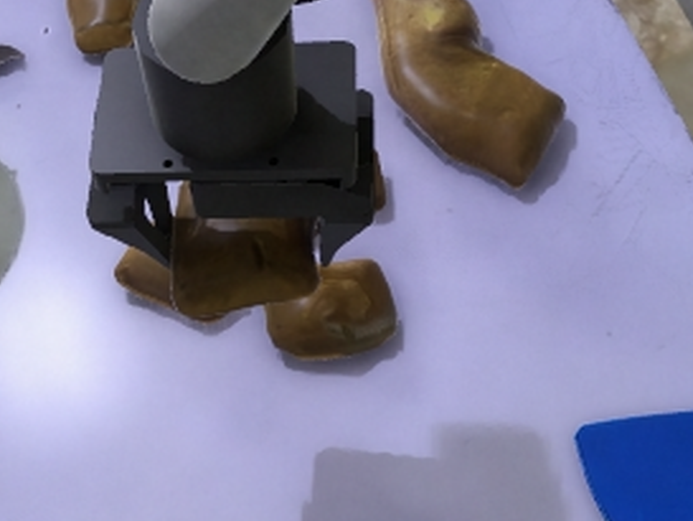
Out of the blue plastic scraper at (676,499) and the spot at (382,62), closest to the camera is the blue plastic scraper at (676,499).
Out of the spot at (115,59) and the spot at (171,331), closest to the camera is the spot at (115,59).
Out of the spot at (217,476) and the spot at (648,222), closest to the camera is the spot at (217,476).
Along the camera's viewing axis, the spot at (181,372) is 24.4 inches out.
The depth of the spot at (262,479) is 22.8 inches.
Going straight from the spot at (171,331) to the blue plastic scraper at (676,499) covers 11.4 inches.
